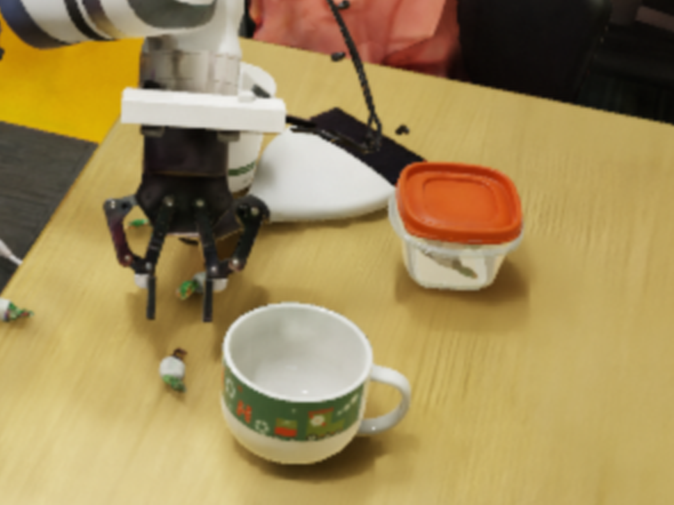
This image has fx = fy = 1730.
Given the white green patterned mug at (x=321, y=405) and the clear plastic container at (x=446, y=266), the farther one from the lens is the clear plastic container.
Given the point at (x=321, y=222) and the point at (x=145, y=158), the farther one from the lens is the point at (x=321, y=222).
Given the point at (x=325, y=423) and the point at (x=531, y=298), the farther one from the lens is the point at (x=531, y=298).
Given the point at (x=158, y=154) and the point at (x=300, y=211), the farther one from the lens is the point at (x=300, y=211).
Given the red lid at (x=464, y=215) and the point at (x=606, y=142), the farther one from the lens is the point at (x=606, y=142).
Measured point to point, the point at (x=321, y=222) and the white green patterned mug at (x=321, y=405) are 36 centimeters apart.
